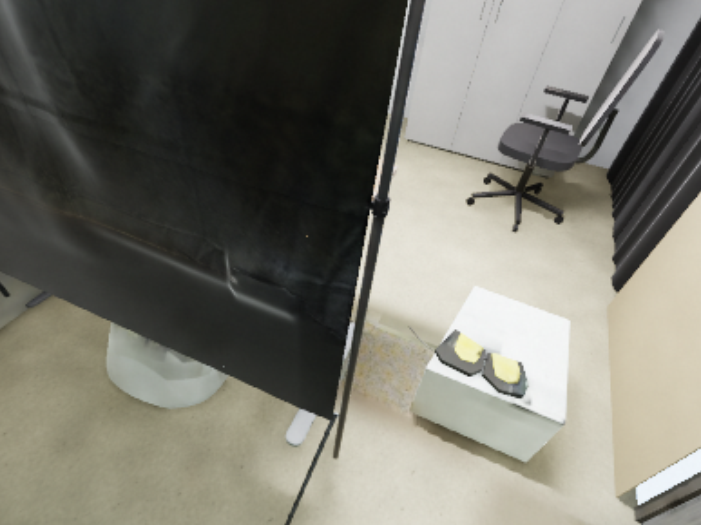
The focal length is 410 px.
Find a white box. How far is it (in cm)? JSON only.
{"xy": [517, 359], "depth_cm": 151.7}
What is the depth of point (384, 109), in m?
0.574
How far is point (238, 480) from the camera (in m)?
1.451
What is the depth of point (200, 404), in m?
1.647
